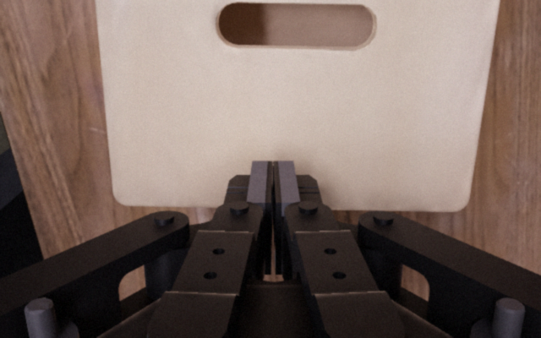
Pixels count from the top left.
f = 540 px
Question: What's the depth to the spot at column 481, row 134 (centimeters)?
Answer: 33.1cm

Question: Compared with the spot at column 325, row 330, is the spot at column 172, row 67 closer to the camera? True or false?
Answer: false

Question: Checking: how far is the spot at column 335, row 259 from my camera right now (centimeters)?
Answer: 10.4cm

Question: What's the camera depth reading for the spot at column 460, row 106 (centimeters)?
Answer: 21.2cm

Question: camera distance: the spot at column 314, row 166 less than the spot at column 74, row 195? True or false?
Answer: true

